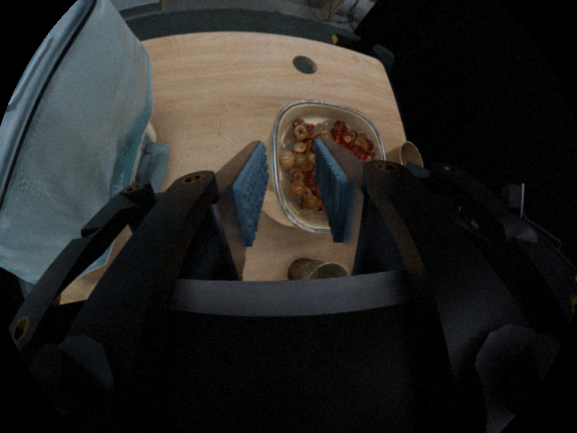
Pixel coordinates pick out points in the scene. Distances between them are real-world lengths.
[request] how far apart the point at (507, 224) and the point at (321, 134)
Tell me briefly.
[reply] Just about 21.0 cm.
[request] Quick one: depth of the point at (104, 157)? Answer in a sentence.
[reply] Its depth is about 10.6 cm.
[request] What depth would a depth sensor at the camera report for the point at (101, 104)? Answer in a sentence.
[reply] It's 8.1 cm away.
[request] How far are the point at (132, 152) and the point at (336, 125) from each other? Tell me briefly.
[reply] Somewhere around 21.0 cm.
